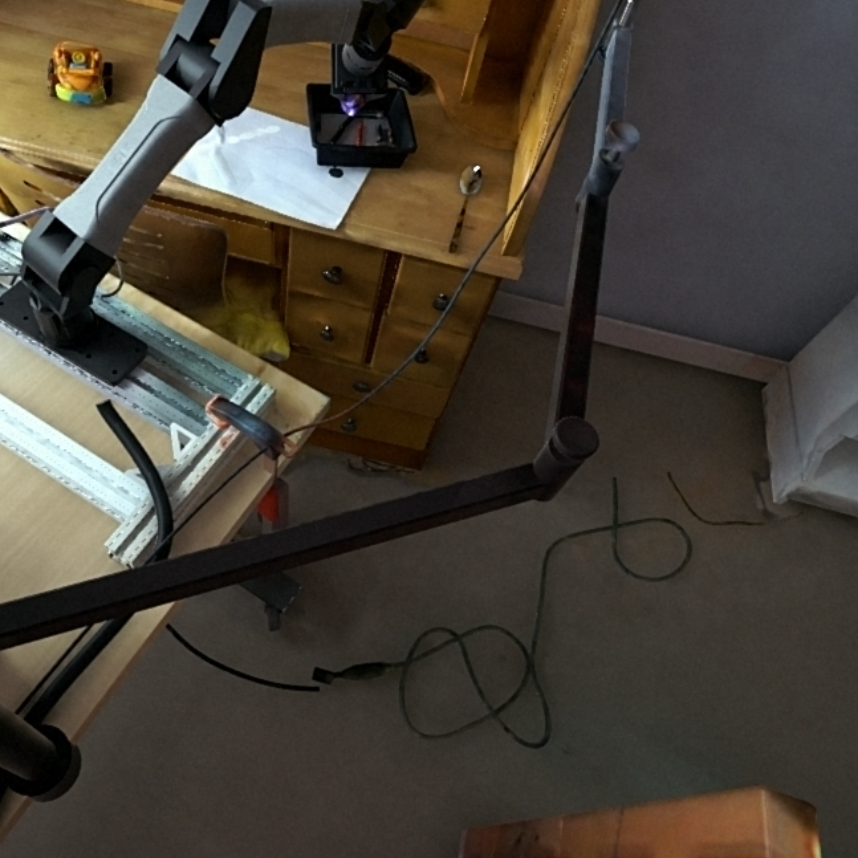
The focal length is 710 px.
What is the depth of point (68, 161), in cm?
112.6
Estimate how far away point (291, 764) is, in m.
1.372
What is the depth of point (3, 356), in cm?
90.6
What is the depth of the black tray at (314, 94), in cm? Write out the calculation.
True size ≈ 17.3 cm
Edge pixels: (309, 125), (412, 125)
Size in the image = 412 - 309 = 103 px
Distance = focal length * true size / size in the image = 710 * 17.3 / 103 = 119.3 cm
